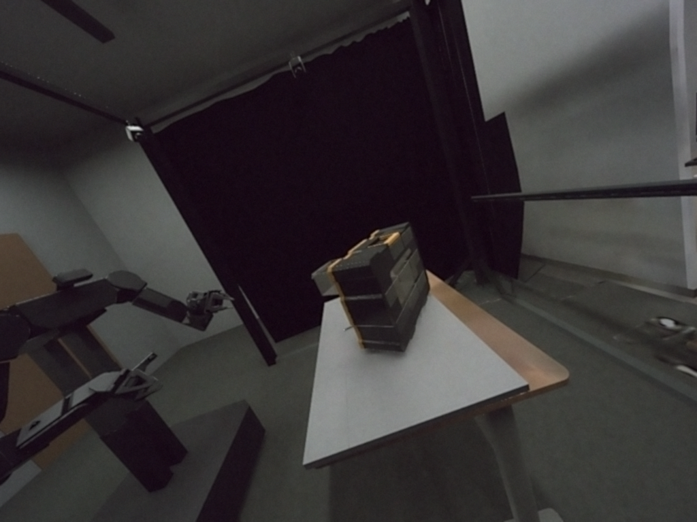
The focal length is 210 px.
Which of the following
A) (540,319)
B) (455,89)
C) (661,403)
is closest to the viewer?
(661,403)

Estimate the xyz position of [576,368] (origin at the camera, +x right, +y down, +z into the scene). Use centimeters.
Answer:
(106.5, 50.3, 100.3)

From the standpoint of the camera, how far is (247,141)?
1613 mm

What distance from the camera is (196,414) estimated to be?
1.730 m

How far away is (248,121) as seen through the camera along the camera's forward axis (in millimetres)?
1580

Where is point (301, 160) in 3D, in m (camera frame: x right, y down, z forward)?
(-0.369, -0.783, 1.677)

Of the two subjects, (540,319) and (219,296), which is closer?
(219,296)

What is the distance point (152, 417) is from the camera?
98.8 centimetres

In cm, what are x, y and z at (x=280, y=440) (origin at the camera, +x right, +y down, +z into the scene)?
(-39.3, 103.1, 123.5)

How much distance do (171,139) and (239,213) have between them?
2.210 ft

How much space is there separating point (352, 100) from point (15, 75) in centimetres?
163.8

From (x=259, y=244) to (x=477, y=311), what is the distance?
5.680 ft

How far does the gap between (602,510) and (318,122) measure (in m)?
2.252

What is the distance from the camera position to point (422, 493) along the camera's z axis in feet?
2.643

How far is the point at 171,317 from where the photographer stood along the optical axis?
1.076 metres

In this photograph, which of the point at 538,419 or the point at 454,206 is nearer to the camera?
the point at 538,419

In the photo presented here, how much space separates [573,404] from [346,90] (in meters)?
2.160

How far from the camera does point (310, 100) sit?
1566mm

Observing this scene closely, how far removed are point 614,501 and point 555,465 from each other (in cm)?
13.1

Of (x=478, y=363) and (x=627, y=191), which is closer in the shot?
(x=478, y=363)

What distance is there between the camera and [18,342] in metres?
0.637

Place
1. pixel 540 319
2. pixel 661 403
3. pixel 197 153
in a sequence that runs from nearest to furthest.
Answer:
pixel 661 403 < pixel 540 319 < pixel 197 153

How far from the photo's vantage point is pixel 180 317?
1114 millimetres
